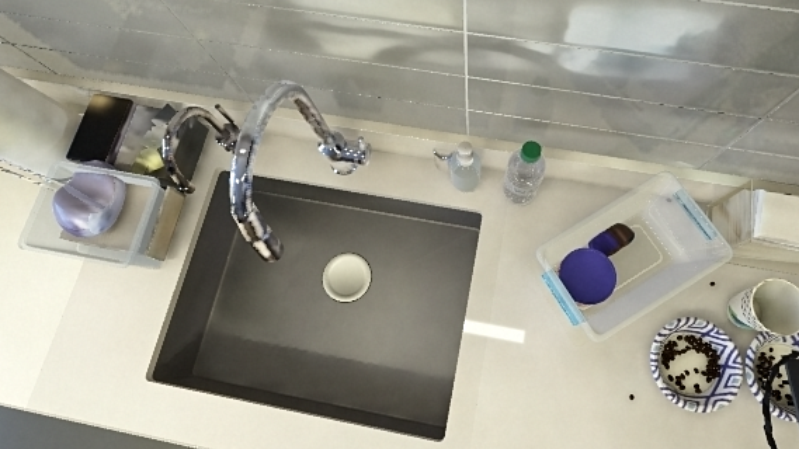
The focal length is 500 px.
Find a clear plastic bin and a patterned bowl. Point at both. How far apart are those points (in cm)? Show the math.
Clear plastic bin: pixel (671, 235), depth ≈ 89.0 cm
Patterned bowl: pixel (709, 403), depth ≈ 81.6 cm
Offset in the image plane ≈ 27.0 cm
Depth offset = 89.0 - 81.6 = 7.4 cm
Total distance = √(offset in the image plane² + depth offset²) = √(27.0² + 7.4²) = 28.0 cm
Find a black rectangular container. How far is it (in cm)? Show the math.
Location: (101, 110)
Opposite edges: (89, 161), (115, 96)
Size in the image = √((115 - 89)² + (161 - 96)²) = 70 px
Real size ≈ 13.2 cm
Distance = focal length · real size / size in the image = 500 · 13.2 / 70 = 94.3 cm
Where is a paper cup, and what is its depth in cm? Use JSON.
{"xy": [784, 319], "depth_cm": 81.9}
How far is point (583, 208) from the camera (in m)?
0.95
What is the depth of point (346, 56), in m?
0.70
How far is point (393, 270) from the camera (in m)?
1.09
